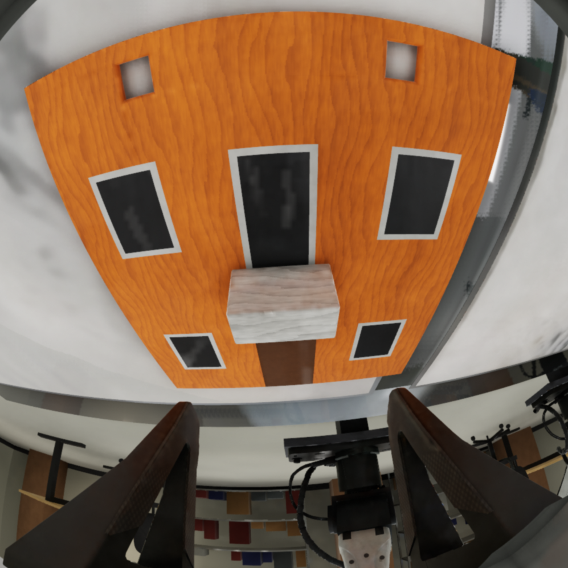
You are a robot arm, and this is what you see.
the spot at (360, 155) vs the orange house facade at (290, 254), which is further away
the orange house facade at (290, 254)
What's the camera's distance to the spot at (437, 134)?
3.5 inches
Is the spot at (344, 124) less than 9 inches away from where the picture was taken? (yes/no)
yes
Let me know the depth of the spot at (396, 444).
3.3 inches
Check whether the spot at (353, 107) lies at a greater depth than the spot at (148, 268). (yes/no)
no
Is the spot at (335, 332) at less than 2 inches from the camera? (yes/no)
no
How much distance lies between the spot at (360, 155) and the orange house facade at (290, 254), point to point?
2.1 inches
